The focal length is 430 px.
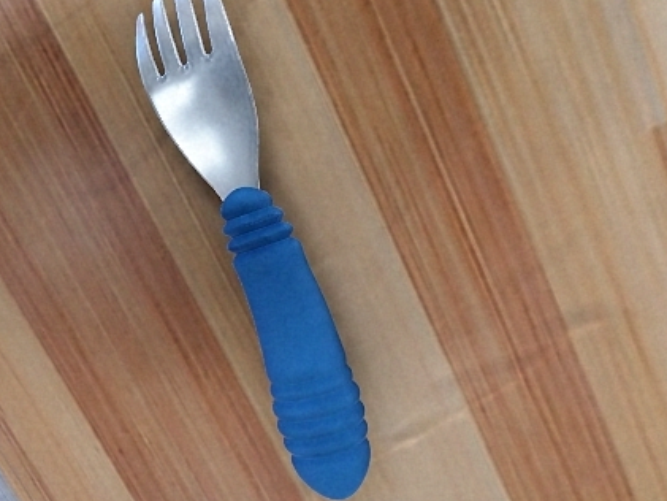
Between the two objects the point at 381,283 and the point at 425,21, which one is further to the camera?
the point at 381,283

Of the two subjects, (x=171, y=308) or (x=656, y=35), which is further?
(x=171, y=308)

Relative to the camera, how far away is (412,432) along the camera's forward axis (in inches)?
5.12

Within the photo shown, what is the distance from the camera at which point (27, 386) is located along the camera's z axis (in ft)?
0.48

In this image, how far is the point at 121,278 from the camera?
5.08 inches

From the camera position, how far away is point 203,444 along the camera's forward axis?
143 millimetres

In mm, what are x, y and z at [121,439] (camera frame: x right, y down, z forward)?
(-72, 64, 148)

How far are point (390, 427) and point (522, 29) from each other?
0.357 feet

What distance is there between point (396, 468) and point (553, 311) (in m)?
0.07

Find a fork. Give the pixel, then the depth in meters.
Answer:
[259,235], 0.107 meters

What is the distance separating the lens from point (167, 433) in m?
0.14

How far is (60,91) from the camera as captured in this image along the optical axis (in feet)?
0.37

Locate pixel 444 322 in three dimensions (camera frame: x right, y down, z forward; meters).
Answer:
(0.029, 0.019, 0.119)

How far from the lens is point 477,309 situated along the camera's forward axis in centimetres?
11.6

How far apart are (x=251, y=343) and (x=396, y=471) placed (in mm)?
58

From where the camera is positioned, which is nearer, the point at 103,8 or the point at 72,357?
the point at 103,8

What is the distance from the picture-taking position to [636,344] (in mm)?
113

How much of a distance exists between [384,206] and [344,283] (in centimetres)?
2.4
